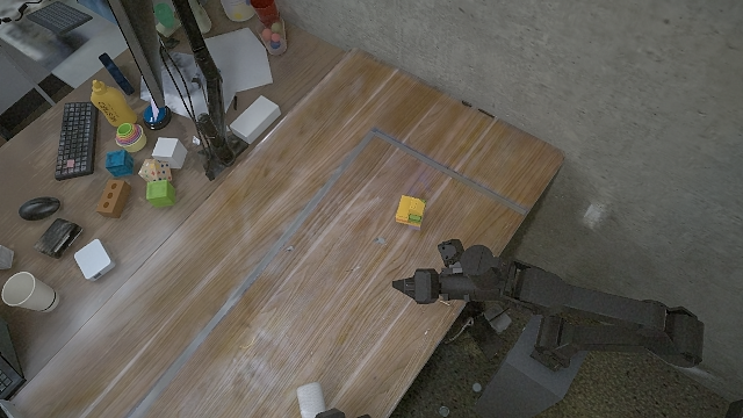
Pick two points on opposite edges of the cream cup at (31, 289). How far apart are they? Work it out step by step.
True size ≈ 8.0 cm
Opposite edges: (28, 308), (34, 277)
Apparent size = √((34 - 28)² + (308 - 277)²) = 32 px
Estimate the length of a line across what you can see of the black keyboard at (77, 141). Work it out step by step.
True size ≈ 11.6 cm
Opposite edges: (59, 140), (96, 143)
Apparent size = √((96 - 59)² + (143 - 140)²) = 37 px
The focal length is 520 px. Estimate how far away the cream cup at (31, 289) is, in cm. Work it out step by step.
Depth = focal length × true size / apparent size = 520 × 8.0 / 32 = 130.0 cm
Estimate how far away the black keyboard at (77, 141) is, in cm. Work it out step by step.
Depth = focal length × true size / apparent size = 520 × 11.6 / 37 = 163.0 cm
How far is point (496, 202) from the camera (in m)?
1.368
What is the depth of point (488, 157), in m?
1.434
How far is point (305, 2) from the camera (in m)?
1.665
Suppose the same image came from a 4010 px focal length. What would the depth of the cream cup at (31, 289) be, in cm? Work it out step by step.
Depth = focal length × true size / apparent size = 4010 × 8.0 / 32 = 1002.5 cm
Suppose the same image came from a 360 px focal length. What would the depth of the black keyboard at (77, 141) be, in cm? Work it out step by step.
Depth = focal length × true size / apparent size = 360 × 11.6 / 37 = 112.9 cm
